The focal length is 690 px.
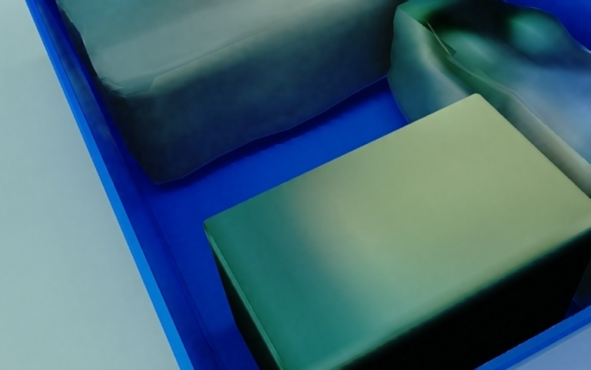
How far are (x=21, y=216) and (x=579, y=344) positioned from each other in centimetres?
23.3

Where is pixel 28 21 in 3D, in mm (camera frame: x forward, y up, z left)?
(397, 93, 153)

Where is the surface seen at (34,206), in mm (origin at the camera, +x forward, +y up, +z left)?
(311, -9, 117)

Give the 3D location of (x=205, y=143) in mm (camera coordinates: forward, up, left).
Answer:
(295, 18, 38)

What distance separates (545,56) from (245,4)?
0.379ft

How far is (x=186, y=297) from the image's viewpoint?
267mm

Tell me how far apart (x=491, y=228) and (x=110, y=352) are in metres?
0.15

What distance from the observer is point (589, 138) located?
0.21 metres

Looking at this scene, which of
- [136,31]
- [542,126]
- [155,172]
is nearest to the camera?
[542,126]

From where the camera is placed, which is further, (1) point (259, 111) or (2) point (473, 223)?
(1) point (259, 111)

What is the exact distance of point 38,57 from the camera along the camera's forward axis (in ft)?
1.23

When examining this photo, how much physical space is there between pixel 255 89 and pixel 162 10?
0.05 metres

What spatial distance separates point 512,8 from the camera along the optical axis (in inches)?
10.50

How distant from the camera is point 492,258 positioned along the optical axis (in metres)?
0.19

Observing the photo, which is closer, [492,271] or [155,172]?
[492,271]

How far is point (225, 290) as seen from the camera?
0.23 m

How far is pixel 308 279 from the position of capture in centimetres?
19.3

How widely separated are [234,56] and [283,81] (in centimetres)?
2.8

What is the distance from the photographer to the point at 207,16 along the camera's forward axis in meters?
0.27

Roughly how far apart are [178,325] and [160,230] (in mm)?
117

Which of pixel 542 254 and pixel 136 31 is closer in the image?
pixel 542 254

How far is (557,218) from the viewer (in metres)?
0.20

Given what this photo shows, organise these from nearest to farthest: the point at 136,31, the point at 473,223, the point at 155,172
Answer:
the point at 473,223 < the point at 136,31 < the point at 155,172
